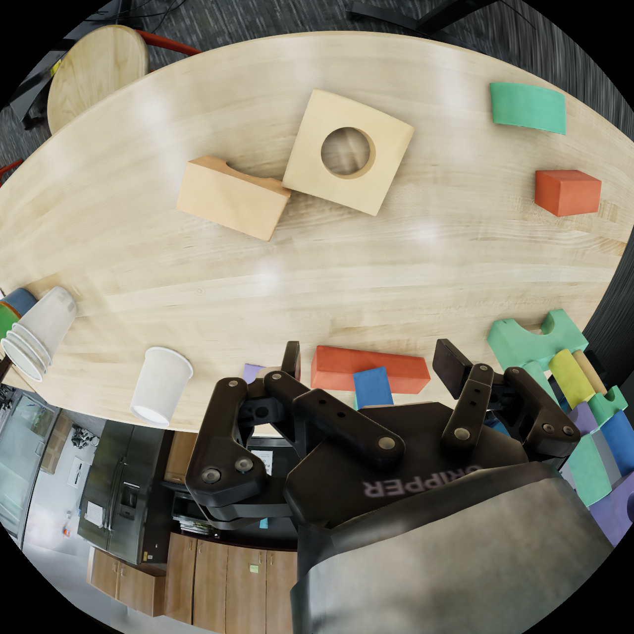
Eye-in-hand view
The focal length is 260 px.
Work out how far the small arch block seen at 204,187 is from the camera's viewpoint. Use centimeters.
The small arch block seen at 204,187 sits about 15.0cm away.

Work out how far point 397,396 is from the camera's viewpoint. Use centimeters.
Point 397,396 sits about 40.1cm away.

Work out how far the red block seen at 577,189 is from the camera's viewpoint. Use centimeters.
The red block seen at 577,189 sits about 13.2cm away.

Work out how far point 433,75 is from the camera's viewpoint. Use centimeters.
Point 433,75 sits about 12.1cm away.

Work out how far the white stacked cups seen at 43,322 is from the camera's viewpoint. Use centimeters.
The white stacked cups seen at 43,322 sits about 19.2cm away.

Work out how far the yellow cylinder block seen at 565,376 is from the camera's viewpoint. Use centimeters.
The yellow cylinder block seen at 565,376 sits about 20.5cm away.

